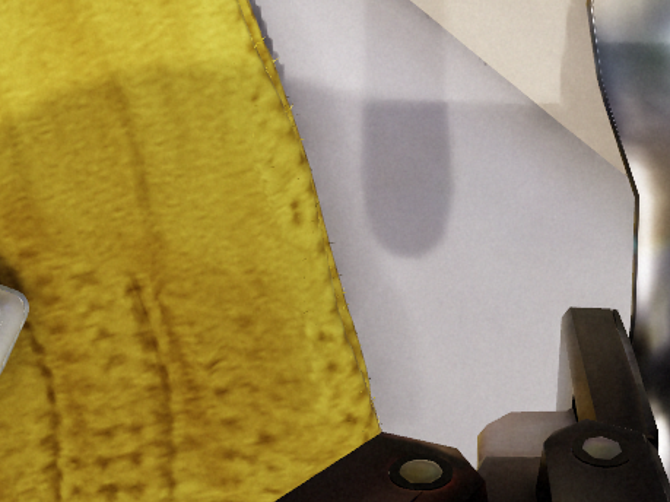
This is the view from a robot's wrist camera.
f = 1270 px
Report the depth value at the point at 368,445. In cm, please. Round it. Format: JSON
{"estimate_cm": 12}
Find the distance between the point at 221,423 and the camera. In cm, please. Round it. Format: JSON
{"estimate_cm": 27}
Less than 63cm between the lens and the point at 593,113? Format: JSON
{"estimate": true}
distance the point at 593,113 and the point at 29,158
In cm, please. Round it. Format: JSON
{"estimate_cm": 12}
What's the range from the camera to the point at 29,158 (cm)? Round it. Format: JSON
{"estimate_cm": 26}
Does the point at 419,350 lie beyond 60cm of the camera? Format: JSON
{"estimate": false}
